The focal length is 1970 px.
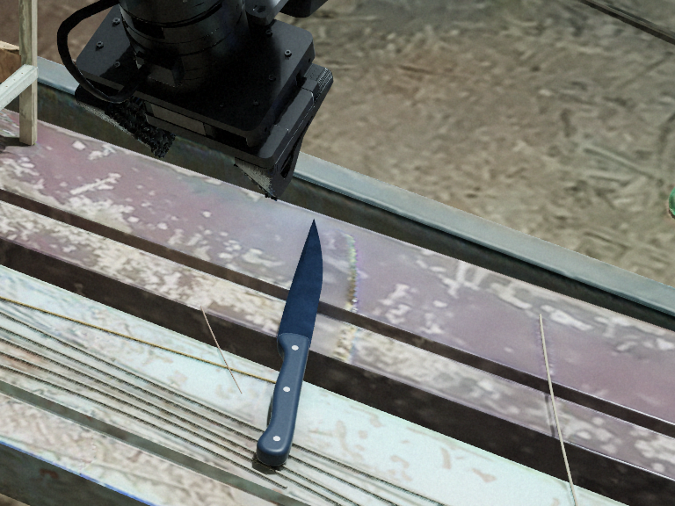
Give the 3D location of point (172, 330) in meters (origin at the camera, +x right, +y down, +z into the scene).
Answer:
(-0.111, 0.052, 1.328)

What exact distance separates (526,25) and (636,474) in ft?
5.170

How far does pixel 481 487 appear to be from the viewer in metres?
1.188

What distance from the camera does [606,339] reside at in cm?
129.9

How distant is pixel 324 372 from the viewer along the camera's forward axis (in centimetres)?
128.9

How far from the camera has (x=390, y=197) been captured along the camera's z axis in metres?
1.474

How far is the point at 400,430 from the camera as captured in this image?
1.220 m

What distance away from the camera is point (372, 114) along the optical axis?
2.518 m

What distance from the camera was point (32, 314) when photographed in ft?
4.196

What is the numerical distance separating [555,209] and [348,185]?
941 millimetres

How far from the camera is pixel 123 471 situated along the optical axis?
3.888 feet

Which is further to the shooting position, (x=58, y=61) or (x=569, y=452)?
(x=58, y=61)

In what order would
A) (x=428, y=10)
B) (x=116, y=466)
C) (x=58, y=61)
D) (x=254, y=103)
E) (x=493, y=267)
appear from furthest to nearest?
1. (x=428, y=10)
2. (x=58, y=61)
3. (x=493, y=267)
4. (x=116, y=466)
5. (x=254, y=103)

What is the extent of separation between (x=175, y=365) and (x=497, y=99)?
1.380m

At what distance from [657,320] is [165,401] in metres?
0.381

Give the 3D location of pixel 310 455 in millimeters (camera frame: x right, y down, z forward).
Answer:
(-16, 123, 1197)

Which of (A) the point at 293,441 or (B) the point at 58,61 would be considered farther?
(B) the point at 58,61

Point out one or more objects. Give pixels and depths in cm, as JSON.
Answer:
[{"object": "black handled knife", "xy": [298, 301], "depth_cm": 129.7}]
